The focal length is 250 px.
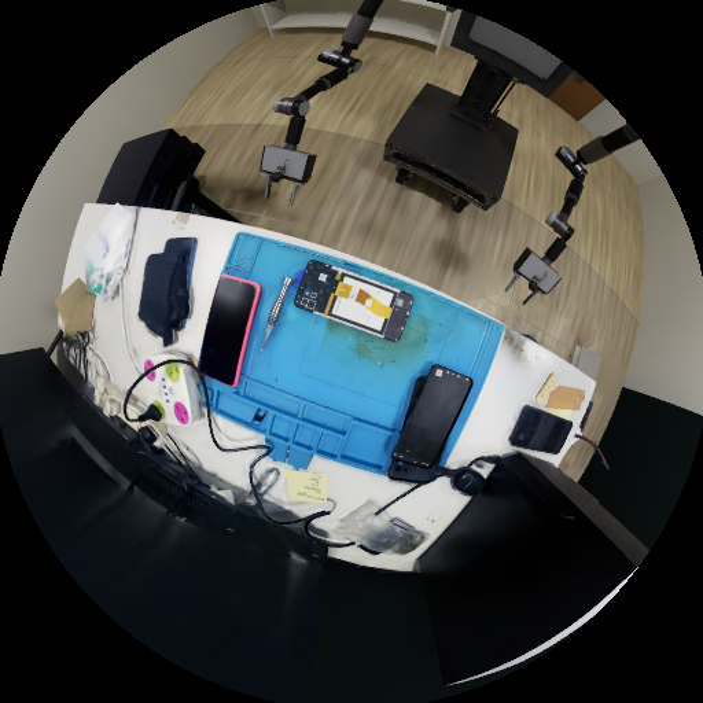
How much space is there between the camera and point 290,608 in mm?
196

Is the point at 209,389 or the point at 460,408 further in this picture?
the point at 209,389

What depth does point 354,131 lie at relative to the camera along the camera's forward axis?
1.026 m

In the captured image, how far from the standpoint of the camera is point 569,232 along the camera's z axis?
0.463 m

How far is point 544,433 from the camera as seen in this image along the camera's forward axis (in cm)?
36.3

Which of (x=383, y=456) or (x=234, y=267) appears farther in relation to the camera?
(x=383, y=456)

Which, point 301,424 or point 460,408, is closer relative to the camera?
point 460,408

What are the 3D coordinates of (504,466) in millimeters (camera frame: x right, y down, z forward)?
(281, 210, 360)

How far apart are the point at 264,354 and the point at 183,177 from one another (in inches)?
30.44

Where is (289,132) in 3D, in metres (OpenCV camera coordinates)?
(-0.165, -0.579, 0.458)

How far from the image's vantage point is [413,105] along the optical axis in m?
0.667

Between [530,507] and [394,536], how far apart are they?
0.900ft

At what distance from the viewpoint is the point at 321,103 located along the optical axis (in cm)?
99.2

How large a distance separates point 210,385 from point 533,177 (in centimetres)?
195.6

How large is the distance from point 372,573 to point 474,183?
1319 millimetres

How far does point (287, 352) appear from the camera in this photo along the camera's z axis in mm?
365

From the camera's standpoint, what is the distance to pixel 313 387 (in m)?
0.372
